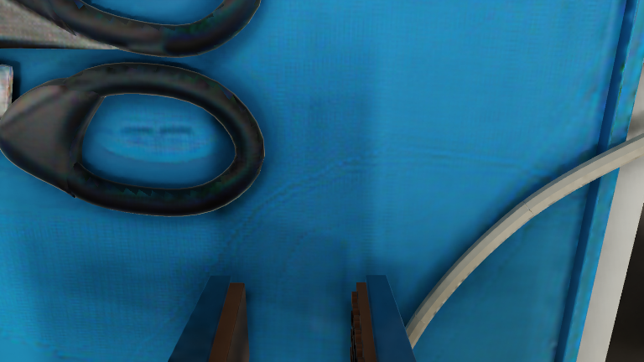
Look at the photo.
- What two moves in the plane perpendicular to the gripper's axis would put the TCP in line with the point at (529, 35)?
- 1.8 in right / 2.3 in up
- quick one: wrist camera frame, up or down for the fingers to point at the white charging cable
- up
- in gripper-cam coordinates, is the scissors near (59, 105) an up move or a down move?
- up
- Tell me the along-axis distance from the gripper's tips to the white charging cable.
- about 0.3 in
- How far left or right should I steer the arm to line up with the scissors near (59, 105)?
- 1.8 in left
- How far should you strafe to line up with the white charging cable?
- 1.4 in right
